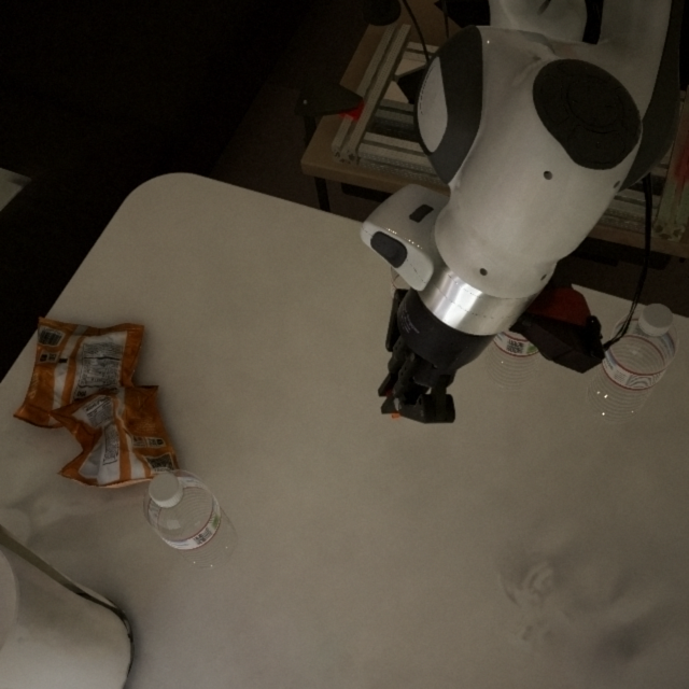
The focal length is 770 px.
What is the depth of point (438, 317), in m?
0.545
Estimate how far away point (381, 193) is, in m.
1.184
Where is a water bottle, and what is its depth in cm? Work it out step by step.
Position in the image: (191, 522)
Edge pixels: (166, 542), (217, 500)
Apparent size = √((217 - 166)² + (542 - 500)²) = 66 px
Actual size ≈ 6.0 cm
Distance from the camera = focal length · actual size / apparent size = 770 · 6.0 / 66 = 70.0 cm
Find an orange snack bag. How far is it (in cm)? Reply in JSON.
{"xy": [123, 460], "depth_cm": 84.3}
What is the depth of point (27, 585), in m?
0.581
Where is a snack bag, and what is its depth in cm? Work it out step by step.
Position in the image: (69, 349)
Edge pixels: (34, 366), (132, 383)
Apparent size = √((132 - 34)² + (383 - 366)²) = 99 px
Actual size ≈ 11.7 cm
Distance from the camera = focal length · actual size / apparent size = 770 · 11.7 / 99 = 91.0 cm
